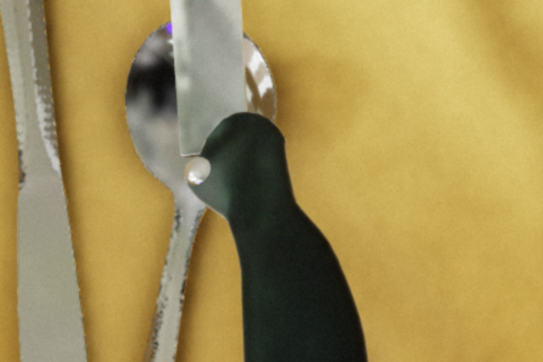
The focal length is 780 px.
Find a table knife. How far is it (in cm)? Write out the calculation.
Location: (42, 273)
Endpoints: (17, 232), (71, 227)
Apparent size = √((71 - 17)² + (232 - 227)²) = 54 px
Physical size ≈ 1.5 cm
Depth = focal length × physical size / apparent size = 780 × 1.5 / 54 = 21.7 cm
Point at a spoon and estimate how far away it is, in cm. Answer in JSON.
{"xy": [153, 130], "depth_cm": 21.9}
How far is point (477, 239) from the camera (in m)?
0.219
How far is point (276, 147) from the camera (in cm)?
15.2
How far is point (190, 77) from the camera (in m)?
0.163
